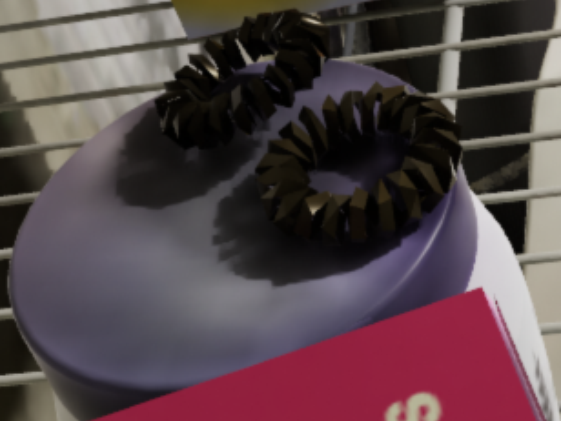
<question>Say the depth of the spot at (79, 310). In m, please. Format: JSON</question>
<answer>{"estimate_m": 0.244}</answer>
<question>Straight-line distance, the spot at (184, 92) to the spot at (144, 372)? In m, please. Format: JSON</question>
<answer>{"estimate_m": 0.064}</answer>
<question>How far away does the spot at (148, 381) sit from the point where this was shot? In m, please. Format: JSON</question>
<answer>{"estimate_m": 0.226}</answer>
<question>Figure out the depth difference between the spot at (489, 62) and the closer spot at (184, 92)
In m, please. Format: JSON</question>
<answer>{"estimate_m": 1.076}</answer>
<question>Say the depth of the spot at (195, 48). In m, please. Format: JSON</question>
<answer>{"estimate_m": 1.012}</answer>
<question>Estimate the distance from the camera to the spot at (153, 108). In m, please. Format: JSON</question>
<answer>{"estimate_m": 0.284}</answer>
<question>Where along the depth axis is the spot at (144, 372), counting from the camera? In m, please. Format: JSON</question>
<answer>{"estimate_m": 0.228}</answer>
